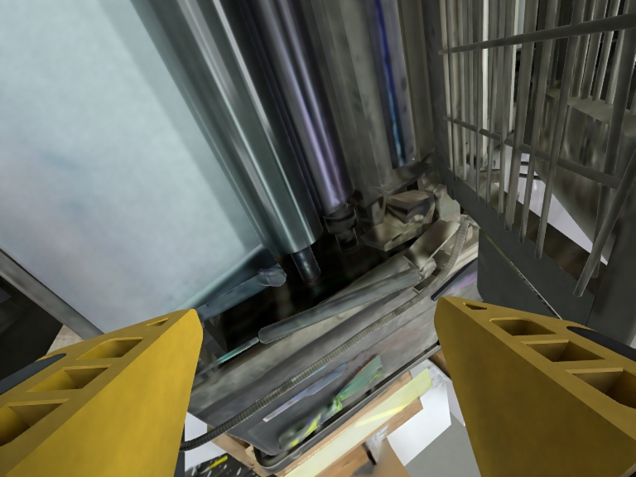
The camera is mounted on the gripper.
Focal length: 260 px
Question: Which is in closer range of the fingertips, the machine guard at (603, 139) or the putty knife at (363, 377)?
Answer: Should be the machine guard.

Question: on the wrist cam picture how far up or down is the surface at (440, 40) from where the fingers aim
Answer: About 10.8 cm up.

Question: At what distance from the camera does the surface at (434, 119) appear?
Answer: I'd say 28.6 cm.

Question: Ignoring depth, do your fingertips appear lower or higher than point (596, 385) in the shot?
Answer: In the shot, the fingertips appear higher than point (596, 385).

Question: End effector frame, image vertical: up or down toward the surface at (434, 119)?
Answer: It's up.

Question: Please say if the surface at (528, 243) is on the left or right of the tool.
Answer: Hmm, right.

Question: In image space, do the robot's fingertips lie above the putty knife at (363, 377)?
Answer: Yes.

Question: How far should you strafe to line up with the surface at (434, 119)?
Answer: It comes to 13.5 cm right.

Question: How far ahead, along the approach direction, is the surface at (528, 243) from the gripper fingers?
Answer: About 6.6 cm.

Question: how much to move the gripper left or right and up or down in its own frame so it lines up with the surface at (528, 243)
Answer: The gripper should go 13.4 cm right and 1.2 cm down.

